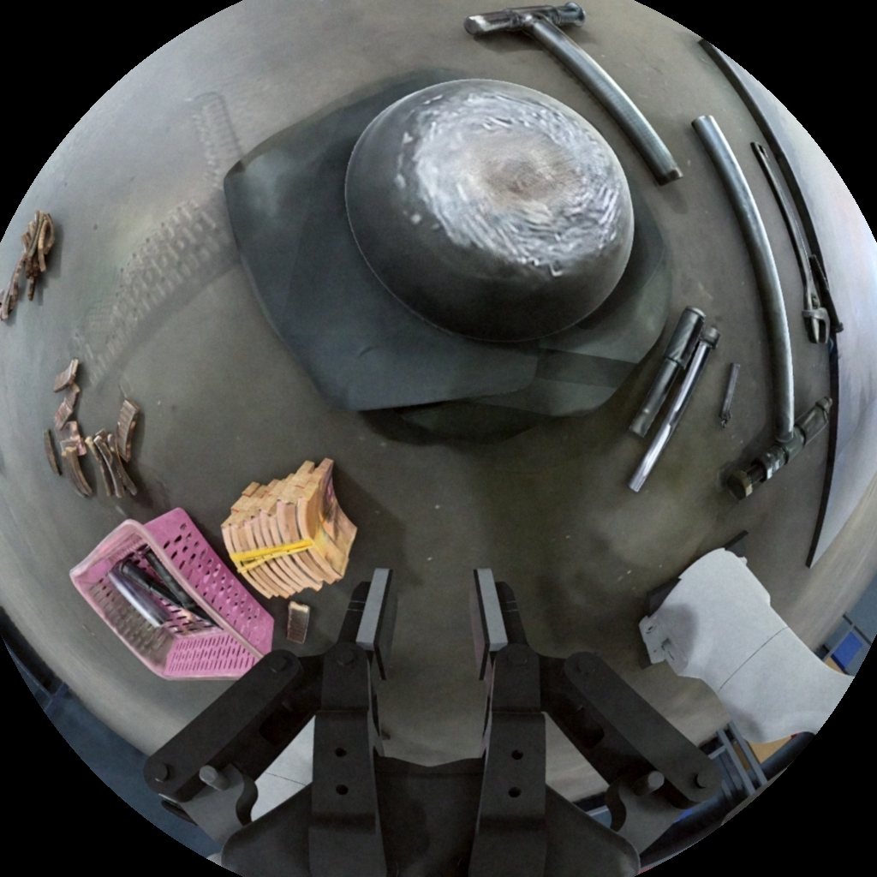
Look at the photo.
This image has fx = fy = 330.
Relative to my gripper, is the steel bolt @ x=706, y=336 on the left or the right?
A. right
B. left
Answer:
A. right
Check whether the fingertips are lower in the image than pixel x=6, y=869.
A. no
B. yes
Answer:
A. no
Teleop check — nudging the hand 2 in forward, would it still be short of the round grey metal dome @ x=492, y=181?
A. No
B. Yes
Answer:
B. Yes
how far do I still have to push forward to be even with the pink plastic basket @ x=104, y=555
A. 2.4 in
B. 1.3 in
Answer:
A. 2.4 in
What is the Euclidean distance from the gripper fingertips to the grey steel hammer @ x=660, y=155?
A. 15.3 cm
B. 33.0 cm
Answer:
B. 33.0 cm
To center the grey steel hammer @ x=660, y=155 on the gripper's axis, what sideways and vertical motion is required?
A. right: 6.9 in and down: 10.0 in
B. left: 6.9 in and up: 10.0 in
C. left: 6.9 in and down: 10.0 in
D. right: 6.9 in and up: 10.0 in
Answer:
D. right: 6.9 in and up: 10.0 in
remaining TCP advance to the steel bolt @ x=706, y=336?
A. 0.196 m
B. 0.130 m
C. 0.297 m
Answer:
B. 0.130 m
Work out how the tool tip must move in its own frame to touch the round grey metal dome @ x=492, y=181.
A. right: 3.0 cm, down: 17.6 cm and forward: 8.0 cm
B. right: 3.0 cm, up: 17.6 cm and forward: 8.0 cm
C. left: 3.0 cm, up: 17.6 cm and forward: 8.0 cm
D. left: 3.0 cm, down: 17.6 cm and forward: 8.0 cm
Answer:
B. right: 3.0 cm, up: 17.6 cm and forward: 8.0 cm
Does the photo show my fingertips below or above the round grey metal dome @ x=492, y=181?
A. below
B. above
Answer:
A. below
